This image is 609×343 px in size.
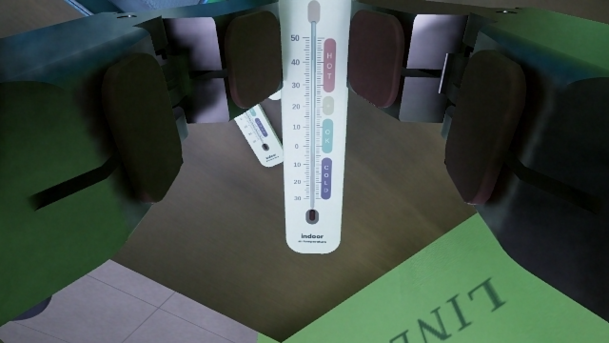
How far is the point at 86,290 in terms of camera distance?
5.266ft

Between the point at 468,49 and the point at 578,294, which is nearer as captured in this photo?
the point at 578,294

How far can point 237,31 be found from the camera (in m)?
0.101

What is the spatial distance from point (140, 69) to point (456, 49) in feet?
0.277

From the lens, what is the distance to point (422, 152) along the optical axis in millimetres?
384

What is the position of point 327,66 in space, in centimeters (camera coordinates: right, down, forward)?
(1.0, -4.6, 14.3)

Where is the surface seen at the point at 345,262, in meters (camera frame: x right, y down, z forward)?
(0.061, 0.133, 0.479)

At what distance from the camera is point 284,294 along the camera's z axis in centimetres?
51.5

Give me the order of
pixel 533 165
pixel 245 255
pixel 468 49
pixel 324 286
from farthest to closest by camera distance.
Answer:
pixel 324 286, pixel 245 255, pixel 468 49, pixel 533 165

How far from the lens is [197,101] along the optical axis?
0.108 meters

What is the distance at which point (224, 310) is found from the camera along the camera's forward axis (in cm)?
53.2

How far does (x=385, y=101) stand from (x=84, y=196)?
0.090 meters

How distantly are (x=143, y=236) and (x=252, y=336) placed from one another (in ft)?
5.308

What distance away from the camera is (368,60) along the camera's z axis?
0.115 m

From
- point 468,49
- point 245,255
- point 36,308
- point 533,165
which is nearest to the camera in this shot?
point 533,165

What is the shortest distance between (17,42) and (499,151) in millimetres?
93

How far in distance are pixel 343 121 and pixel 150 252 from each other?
0.412 metres

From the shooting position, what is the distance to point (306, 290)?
509 mm

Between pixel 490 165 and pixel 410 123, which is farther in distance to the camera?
pixel 410 123

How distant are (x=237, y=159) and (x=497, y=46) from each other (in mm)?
343

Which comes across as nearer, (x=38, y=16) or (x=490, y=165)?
(x=490, y=165)

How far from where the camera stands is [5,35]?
1.020ft

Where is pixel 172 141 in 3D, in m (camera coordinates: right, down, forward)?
(-0.032, -0.007, 0.079)
